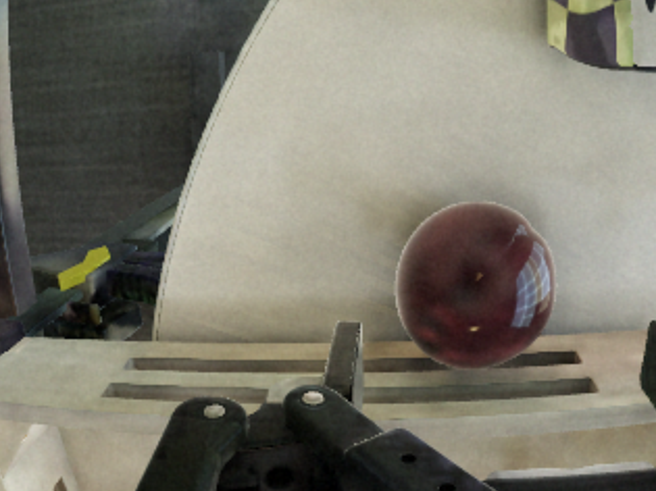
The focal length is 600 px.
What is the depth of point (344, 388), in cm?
12.2
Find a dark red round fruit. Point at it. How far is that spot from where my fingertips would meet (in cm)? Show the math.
Where the fingertips would meet: pixel (504, 338), depth: about 16.9 cm
Dark red round fruit: pixel (461, 252), depth: about 17.7 cm
Ahead = object depth - fingertip depth = 17.7 - 16.9 = 0.8 cm
Right of the fingertips: about -1.2 cm
Down from the fingertips: about -2.4 cm
Total distance = sqrt(ahead^2 + right^2 + down^2) = sqrt(0.8^2 + (-1.2)^2 + (-2.4)^2) = 2.8 cm
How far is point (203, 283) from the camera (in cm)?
22.7
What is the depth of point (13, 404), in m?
0.182
